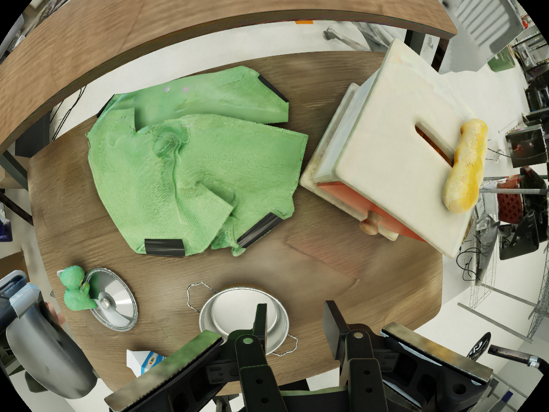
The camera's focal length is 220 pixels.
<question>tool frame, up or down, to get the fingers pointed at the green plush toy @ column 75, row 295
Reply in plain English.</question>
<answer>In the gripper frame, pointing straight at the green plush toy @ column 75, row 295 requires the gripper to move down.</answer>
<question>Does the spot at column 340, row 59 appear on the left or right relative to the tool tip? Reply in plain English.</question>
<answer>In the photo, the spot at column 340, row 59 is found to the right of the gripper.</answer>
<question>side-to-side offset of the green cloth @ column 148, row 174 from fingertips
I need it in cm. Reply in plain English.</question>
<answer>Taken left-right from the claw, the green cloth @ column 148, row 174 is located 14.9 cm left.</answer>
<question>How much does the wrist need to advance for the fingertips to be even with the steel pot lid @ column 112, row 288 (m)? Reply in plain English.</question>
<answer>Only counting the approach direction, the steel pot lid @ column 112, row 288 is forward of the fingertip plane by 0.081 m.</answer>
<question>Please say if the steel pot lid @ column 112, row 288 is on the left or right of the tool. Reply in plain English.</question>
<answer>From the hand's current position, the steel pot lid @ column 112, row 288 is to the left.</answer>
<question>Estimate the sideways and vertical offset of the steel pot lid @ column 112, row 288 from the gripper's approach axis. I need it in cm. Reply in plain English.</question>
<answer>To line the gripper up with the steel pot lid @ column 112, row 288 in its own frame, it should move 22.5 cm left and 4.1 cm down.</answer>
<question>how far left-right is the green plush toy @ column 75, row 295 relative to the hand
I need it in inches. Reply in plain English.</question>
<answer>The horizontal offset in the image from the tool tip to the green plush toy @ column 75, row 295 is 10.9 in left.</answer>
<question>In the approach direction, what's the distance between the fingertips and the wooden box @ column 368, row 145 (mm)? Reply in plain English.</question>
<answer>The approach depth from the fingertips to the wooden box @ column 368, row 145 is about 9 mm.</answer>
